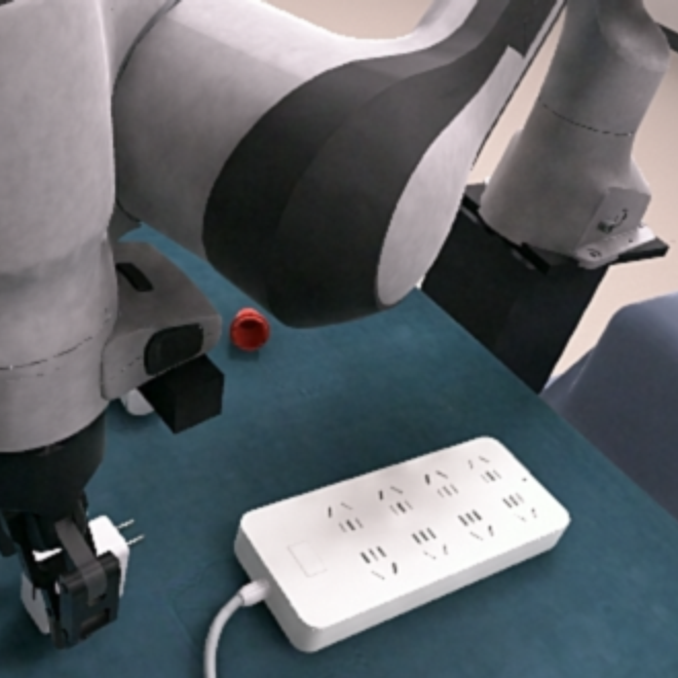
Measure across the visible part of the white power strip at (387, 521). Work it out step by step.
Physical span ≈ 9.4 cm
Opposite edges: (367, 474), (423, 603)
Span in pixels = √((423 - 367)² + (603 - 474)²) = 141 px
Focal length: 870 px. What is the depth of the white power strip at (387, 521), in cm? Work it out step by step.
Depth = focal length · physical span / span in pixels = 870 · 9.4 / 141 = 58.0 cm
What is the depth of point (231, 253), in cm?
29.6
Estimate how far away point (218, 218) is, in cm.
29.2
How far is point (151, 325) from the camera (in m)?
0.352
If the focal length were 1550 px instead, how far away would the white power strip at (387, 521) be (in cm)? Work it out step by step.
Depth = focal length · physical span / span in pixels = 1550 · 9.4 / 141 = 103.3 cm
